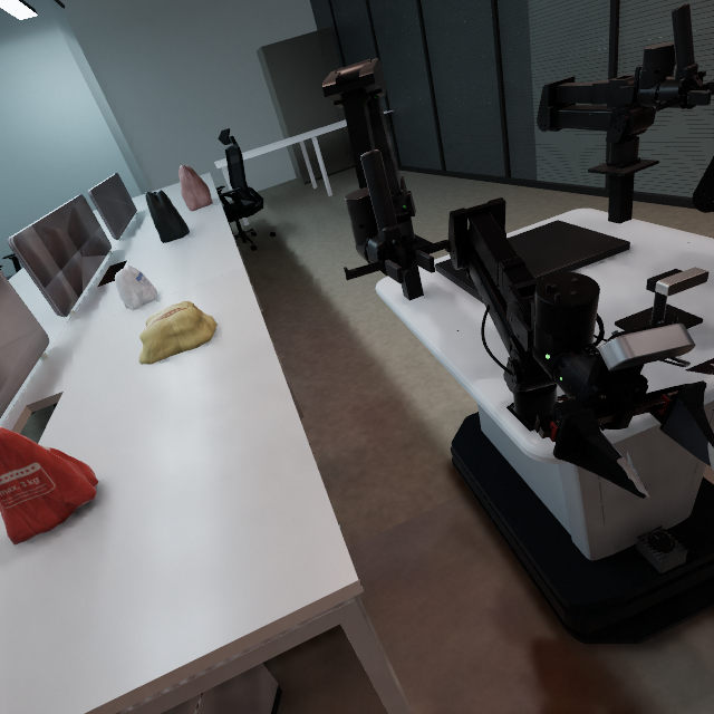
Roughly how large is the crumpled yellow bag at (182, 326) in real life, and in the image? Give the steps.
Physical size ~ 20.3 cm
Opposite edges: (141, 341), (211, 316)
Apparent size = sqrt((211 - 141)**2 + (341 - 316)**2) = 74 px
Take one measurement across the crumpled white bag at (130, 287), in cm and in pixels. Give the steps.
Physical size ~ 12.1 cm
Opposite edges: (119, 294), (148, 278)
Apparent size = sqrt((148 - 119)**2 + (294 - 278)**2) = 33 px
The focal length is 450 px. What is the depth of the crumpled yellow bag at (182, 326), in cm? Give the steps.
Depth = focal length * physical size / apparent size = 450 * 20.3 / 74 = 123.4 cm
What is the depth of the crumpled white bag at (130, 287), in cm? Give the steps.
Depth = focal length * physical size / apparent size = 450 * 12.1 / 33 = 165.0 cm
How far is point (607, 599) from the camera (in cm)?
100.7
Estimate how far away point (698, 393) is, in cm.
42.3
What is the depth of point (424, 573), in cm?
129.5
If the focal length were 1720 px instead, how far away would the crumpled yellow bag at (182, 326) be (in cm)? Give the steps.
Depth = focal length * physical size / apparent size = 1720 * 20.3 / 74 = 471.8 cm
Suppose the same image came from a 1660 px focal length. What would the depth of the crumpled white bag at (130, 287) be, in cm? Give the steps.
Depth = focal length * physical size / apparent size = 1660 * 12.1 / 33 = 608.7 cm
